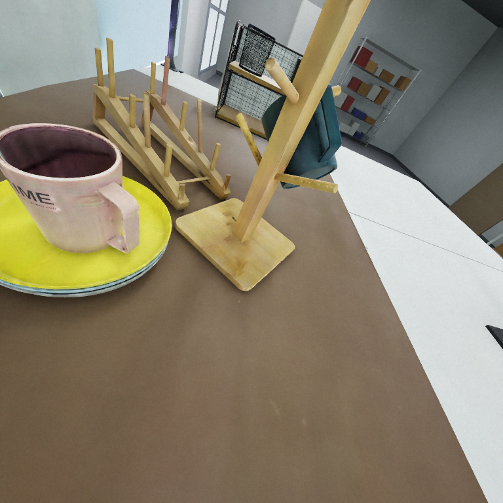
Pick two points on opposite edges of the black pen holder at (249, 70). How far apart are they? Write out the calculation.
True size ≈ 8.1 cm
Edges: (243, 46), (269, 55)
Size in pixels = √((269 - 243)² + (55 - 46)²) = 28 px
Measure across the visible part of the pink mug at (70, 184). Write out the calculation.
True size ≈ 12.1 cm
Edges: (70, 125), (70, 252)
Size in pixels = 252 - 125 = 127 px
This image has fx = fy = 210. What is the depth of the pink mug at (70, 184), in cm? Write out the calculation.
Depth = focal length × true size / size in pixels = 210 × 12.1 / 127 = 20.0 cm
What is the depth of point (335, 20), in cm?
17.4
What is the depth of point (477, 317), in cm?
48.5
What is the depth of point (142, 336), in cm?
21.6
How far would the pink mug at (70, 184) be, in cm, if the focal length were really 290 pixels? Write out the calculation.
Depth = focal length × true size / size in pixels = 290 × 12.1 / 127 = 27.6 cm
